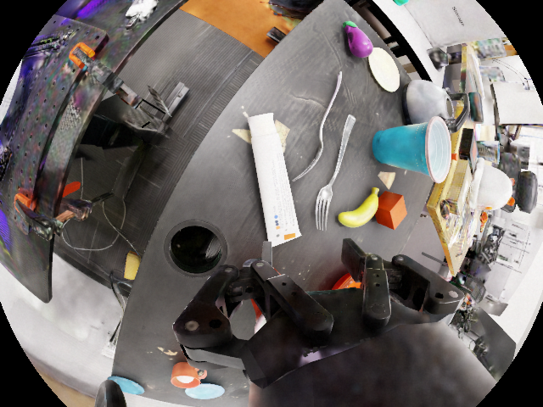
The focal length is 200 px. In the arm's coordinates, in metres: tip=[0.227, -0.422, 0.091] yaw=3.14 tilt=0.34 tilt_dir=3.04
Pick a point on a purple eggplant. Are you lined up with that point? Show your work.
Purple eggplant: at (357, 49)
Where the gripper would land: (270, 217)
Gap right in the image ≈ 0.153 m
Gap up in the image ≈ 0.262 m
Image right, in the arm's axes = (cos(yaw), sin(yaw)) = (cos(3.14), sin(3.14)) = (-1.000, 0.002)
Image up, in the arm's axes = (-sin(yaw), cos(yaw)) = (-0.002, -1.000)
Move = gap right × image right + gap up × image up = 0.153 × (-1.000, 0.002) + 0.262 × (-0.002, -1.000) = (-0.154, -0.262) m
Target = tip + move = (0.227, -0.422) + (-0.154, -0.262) = (0.073, -0.684) m
Distance to move = √((-0.154)² + (-0.262)²) = 0.304 m
Lined up (within 0.02 m)? 0.304 ≥ 0.02, so no
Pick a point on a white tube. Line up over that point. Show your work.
White tube: at (281, 216)
Where the gripper would land: (270, 217)
Gap right in the image ≈ 0.015 m
Gap up in the image ≈ 0.000 m
Image right, in the arm's axes = (cos(yaw), sin(yaw)) = (cos(3.14), sin(3.14)) = (-1.000, 0.002)
Image up, in the arm's axes = (-sin(yaw), cos(yaw)) = (-0.002, -1.000)
Move = gap right × image right + gap up × image up = 0.015 × (-1.000, 0.002) + 0.000 × (-0.002, -1.000) = (-0.015, 0.000) m
Target = tip + move = (0.227, -0.422) + (-0.015, 0.000) = (0.212, -0.422) m
Distance to move = √((-0.015)² + 0.000²) = 0.015 m
Already lined up (within 0.02 m)? 0.015 < 0.02, so yes
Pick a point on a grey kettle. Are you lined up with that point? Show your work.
Grey kettle: at (435, 101)
Where the gripper would land: (270, 217)
Gap right in the image ≈ 0.319 m
Gap up in the image ≈ 0.202 m
Image right, in the arm's axes = (cos(yaw), sin(yaw)) = (cos(3.14), sin(3.14)) = (-1.000, 0.002)
Image up, in the arm's axes = (-sin(yaw), cos(yaw)) = (-0.002, -1.000)
Move = gap right × image right + gap up × image up = 0.319 × (-1.000, 0.002) + 0.202 × (-0.002, -1.000) = (-0.319, -0.201) m
Target = tip + move = (0.227, -0.422) + (-0.319, -0.201) = (-0.092, -0.623) m
Distance to move = √((-0.319)² + (-0.201)²) = 0.377 m
Lined up (within 0.02 m)? 0.377 ≥ 0.02, so no
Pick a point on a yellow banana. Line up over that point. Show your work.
Yellow banana: at (357, 220)
Where the gripper would land: (270, 217)
Gap right in the image ≈ 0.142 m
Gap up in the image ≈ -0.020 m
Image right, in the arm's axes = (cos(yaw), sin(yaw)) = (cos(3.14), sin(3.14)) = (-1.000, 0.002)
Image up, in the arm's axes = (-sin(yaw), cos(yaw)) = (-0.002, -1.000)
Move = gap right × image right + gap up × image up = 0.142 × (-1.000, 0.002) + (-0.020) × (-0.002, -1.000) = (-0.142, 0.020) m
Target = tip + move = (0.227, -0.422) + (-0.142, 0.020) = (0.085, -0.402) m
Distance to move = √((-0.142)² + 0.020²) = 0.143 m
Already lined up (within 0.02 m)? 0.143 ≥ 0.02, so no
